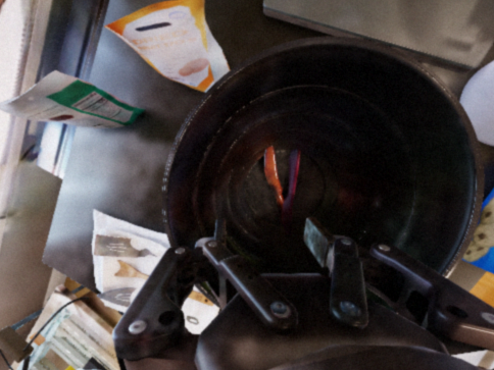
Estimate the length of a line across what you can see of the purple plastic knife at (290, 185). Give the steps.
Physical span: about 17.0 cm
Edges: (285, 232), (295, 148)
Span in the image = sqrt((295 - 285)^2 + (232 - 148)^2) = 85 px
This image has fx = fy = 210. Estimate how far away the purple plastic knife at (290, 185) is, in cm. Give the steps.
Distance from the camera = focal length * physical span / span in the image = 210 * 17.0 / 85 = 42.0 cm
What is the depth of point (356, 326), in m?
0.070
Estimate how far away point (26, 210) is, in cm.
108.6
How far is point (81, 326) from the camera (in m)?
0.621
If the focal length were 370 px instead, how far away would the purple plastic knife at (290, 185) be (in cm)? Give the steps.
Distance from the camera = focal length * physical span / span in the image = 370 * 17.0 / 85 = 74.0 cm
